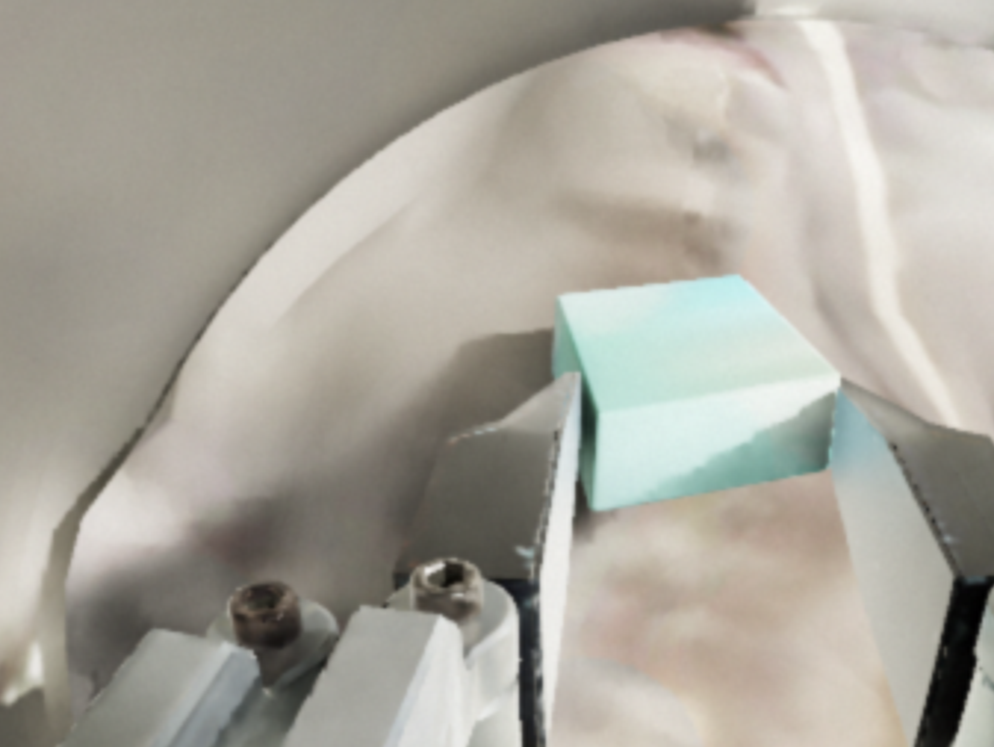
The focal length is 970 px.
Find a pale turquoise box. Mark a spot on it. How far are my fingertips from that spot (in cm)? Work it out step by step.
Where the fingertips would meet: at (701, 393), depth: about 13.2 cm
Pale turquoise box: at (685, 376), depth: about 12.5 cm
Ahead = object depth - fingertip depth = 12.5 - 13.2 = -0.7 cm
Right of the fingertips: about -0.3 cm
Down from the fingertips: about -0.3 cm
Total distance = sqrt(ahead^2 + right^2 + down^2) = sqrt((-0.7)^2 + (-0.3)^2 + (-0.3)^2) = 0.8 cm
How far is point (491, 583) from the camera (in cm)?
7.1
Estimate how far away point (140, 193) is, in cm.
17.1
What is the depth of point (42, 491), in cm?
16.7
